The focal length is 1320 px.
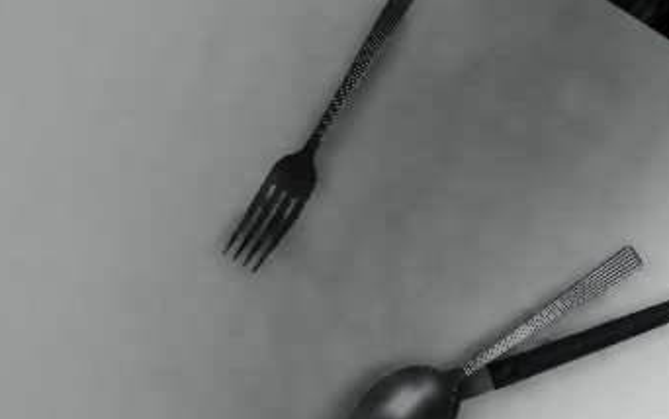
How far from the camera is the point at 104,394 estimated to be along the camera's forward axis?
27.64 inches

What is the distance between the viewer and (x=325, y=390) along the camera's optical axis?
0.700 m

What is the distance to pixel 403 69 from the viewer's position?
71.4cm

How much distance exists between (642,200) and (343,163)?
0.526ft

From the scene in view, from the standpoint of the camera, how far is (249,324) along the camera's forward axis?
0.704 meters

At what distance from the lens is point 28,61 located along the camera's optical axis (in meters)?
0.718

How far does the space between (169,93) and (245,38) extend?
5.1 centimetres

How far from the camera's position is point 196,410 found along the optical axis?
27.58 inches

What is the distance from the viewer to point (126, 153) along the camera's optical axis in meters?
0.713

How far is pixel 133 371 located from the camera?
0.703m

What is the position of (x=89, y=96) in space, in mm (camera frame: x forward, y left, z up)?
(715, 134, 61)

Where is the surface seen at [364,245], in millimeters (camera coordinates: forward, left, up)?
(706, -16, -19)

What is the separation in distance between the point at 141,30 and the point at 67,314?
159 mm

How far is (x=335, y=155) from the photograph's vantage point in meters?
0.711

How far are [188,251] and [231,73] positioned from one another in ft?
0.325

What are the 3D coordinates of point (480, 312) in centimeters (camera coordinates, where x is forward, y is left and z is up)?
(70.2, -7.7, -5.4)

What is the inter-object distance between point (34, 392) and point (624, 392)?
31.1 centimetres

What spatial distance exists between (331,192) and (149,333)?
12.3 centimetres
